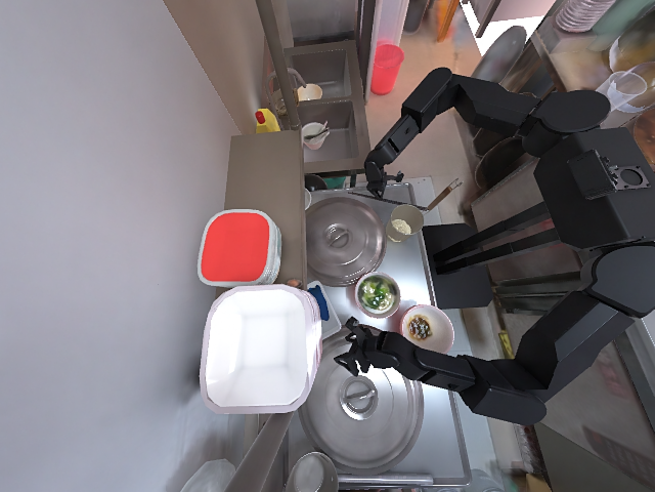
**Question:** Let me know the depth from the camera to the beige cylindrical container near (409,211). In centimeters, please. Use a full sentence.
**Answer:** From the lens, the beige cylindrical container near (409,211) is about 83.2 centimetres away.

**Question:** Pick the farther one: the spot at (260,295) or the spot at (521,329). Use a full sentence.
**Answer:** When the spot at (260,295) and the spot at (521,329) are compared by camera distance, the farther is the spot at (521,329).

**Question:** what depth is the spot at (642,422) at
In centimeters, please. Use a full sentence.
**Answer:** The camera sees the spot at (642,422) at a depth of 74.1 centimetres.

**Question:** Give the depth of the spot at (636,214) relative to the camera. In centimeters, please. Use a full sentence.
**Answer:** The spot at (636,214) appears at a camera distance of 39.1 centimetres.

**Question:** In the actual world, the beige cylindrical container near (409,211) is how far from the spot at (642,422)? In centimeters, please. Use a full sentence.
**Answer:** The real-world distance between the beige cylindrical container near (409,211) and the spot at (642,422) is approximately 117.5 centimetres.

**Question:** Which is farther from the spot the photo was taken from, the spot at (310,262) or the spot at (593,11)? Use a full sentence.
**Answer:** Depth comparison of the spot at (310,262) and the spot at (593,11): the farther is the spot at (593,11).

